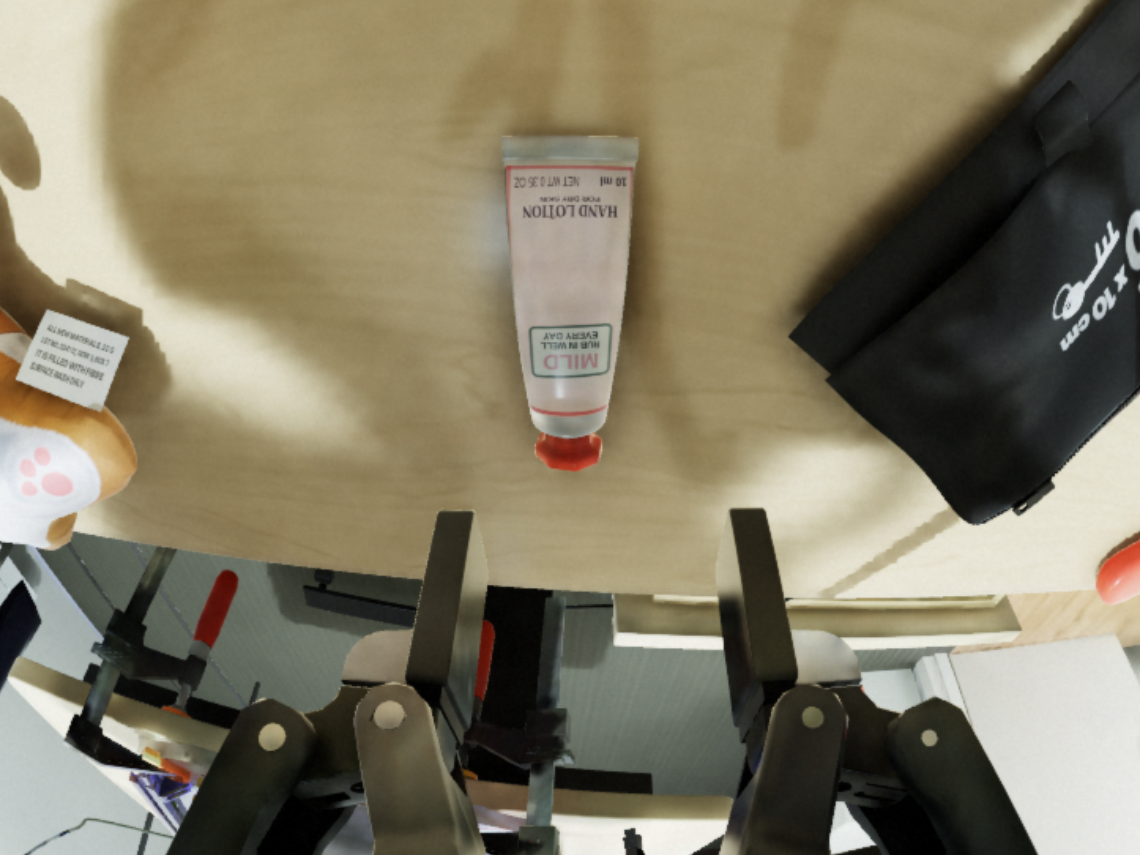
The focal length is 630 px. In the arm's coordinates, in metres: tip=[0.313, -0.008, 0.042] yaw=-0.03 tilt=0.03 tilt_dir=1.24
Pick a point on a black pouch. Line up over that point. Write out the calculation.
Black pouch: at (998, 248)
Spot straight below the gripper: (600, 409)
Error right in the picture ≈ 0.095 m
Error up in the picture ≈ 0.051 m
Picture right, in the arm's axes = (cos(yaw), sin(yaw)) = (cos(-0.03), sin(-0.03)) = (1.000, -0.030)
Picture up, in the arm's axes = (-sin(yaw), cos(yaw)) = (0.030, 1.000)
Move = error right · picture right + error up · picture up = 0.095 · (1.000, -0.030) + 0.051 · (0.030, 1.000) = (0.097, 0.048) m
New position = tip + move = (0.313, -0.008) + (0.097, 0.048) = (0.410, 0.040) m
Distance to move = √(0.097² + 0.048²) = 0.108 m
Already lined up (within 0.02 m)? 0.108 ≥ 0.02, so no
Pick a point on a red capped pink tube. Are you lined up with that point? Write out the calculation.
Red capped pink tube: at (592, 210)
Spot straight below the gripper: (600, 409)
Error right in the picture ≈ -0.001 m
Error up in the picture ≈ 0.048 m
Picture right, in the arm's axes = (cos(yaw), sin(yaw)) = (cos(-0.03), sin(-0.03)) = (1.000, -0.030)
Picture up, in the arm's axes = (-sin(yaw), cos(yaw)) = (0.030, 1.000)
Move = error right · picture right + error up · picture up = -0.001 · (1.000, -0.030) + 0.048 · (0.030, 1.000) = (0.000, 0.048) m
New position = tip + move = (0.313, -0.008) + (0.000, 0.048) = (0.313, 0.040) m
Distance to move = √(0.000² + 0.048²) = 0.048 m
Lined up (within 0.02 m)? 0.048 ≥ 0.02, so no
